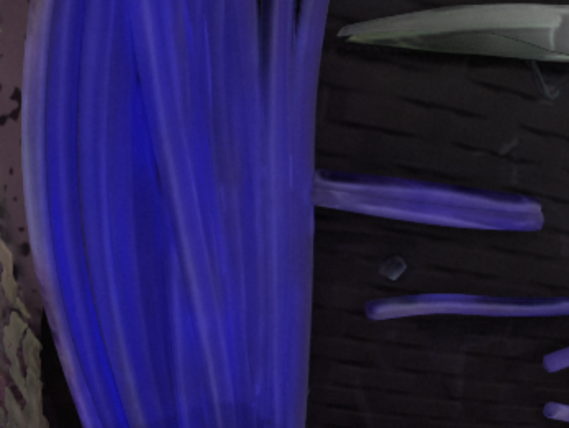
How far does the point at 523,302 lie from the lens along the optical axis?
156 mm

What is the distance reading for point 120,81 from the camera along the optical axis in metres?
0.113

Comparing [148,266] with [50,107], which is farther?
[148,266]

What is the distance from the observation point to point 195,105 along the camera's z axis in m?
0.127

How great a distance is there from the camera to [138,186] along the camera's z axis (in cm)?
12.6

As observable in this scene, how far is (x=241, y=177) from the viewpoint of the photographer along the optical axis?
0.474 ft

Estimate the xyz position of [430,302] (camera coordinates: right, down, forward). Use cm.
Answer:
(4.7, 2.8, 15.8)

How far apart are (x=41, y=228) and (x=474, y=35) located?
0.423 feet

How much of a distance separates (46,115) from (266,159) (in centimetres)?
6.2

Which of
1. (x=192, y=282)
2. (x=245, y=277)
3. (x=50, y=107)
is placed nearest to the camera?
(x=50, y=107)

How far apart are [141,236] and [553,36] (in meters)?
0.130

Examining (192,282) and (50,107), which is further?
(192,282)

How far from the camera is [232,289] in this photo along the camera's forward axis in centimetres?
14.9

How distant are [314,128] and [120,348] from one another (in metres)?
0.083

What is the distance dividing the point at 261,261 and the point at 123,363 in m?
0.051

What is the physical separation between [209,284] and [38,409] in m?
0.083

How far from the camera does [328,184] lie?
149mm

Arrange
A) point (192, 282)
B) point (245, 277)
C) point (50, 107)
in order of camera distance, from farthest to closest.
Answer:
point (245, 277), point (192, 282), point (50, 107)

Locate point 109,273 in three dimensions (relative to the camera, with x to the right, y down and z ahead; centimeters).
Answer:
(-4.6, 1.5, 12.7)

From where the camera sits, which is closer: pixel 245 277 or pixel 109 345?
pixel 109 345

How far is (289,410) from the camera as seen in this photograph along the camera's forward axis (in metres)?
0.173

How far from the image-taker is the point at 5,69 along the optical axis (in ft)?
0.476

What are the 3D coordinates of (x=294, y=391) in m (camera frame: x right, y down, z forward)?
(0.003, 0.061, 0.170)
